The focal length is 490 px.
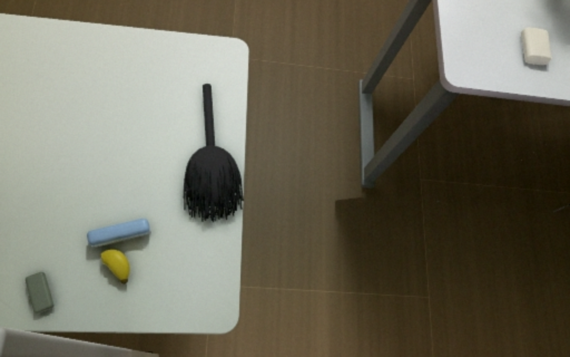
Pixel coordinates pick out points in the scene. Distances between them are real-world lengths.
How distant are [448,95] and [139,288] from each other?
0.836 meters

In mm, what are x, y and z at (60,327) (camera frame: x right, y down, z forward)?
(-364, 241, 795)

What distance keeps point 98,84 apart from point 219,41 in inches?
10.28

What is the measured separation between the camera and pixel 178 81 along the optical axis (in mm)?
984

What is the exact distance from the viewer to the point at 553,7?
1.227 meters

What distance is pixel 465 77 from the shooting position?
110.6cm

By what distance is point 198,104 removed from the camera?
974 mm

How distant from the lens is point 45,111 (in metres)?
0.918

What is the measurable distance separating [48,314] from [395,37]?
49.53 inches

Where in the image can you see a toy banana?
(118, 266)

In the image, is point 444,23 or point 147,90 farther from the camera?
point 444,23

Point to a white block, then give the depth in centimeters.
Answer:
(540,54), 112.5 centimeters

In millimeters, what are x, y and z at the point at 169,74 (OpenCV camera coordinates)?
(-232, -210, 987)

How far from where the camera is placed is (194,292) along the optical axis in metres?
0.848

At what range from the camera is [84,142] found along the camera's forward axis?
909 mm

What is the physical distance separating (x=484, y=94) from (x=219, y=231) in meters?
0.682

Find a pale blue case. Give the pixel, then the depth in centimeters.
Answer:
(118, 232), 82.5 centimeters

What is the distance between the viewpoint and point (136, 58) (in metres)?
0.987

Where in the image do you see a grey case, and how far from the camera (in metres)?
[40, 291], 0.794 metres

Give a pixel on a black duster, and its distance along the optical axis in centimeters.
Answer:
(205,170), 89.7 centimeters

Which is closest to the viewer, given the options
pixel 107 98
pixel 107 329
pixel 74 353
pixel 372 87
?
pixel 74 353

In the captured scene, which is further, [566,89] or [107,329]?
[566,89]
